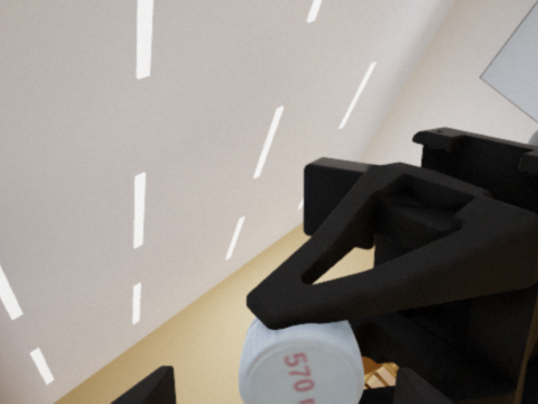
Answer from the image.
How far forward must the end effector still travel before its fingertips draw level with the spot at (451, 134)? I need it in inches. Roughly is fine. 3
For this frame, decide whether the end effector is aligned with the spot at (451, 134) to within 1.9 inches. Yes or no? no
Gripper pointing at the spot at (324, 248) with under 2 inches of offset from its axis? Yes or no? yes
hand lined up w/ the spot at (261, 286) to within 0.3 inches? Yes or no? no
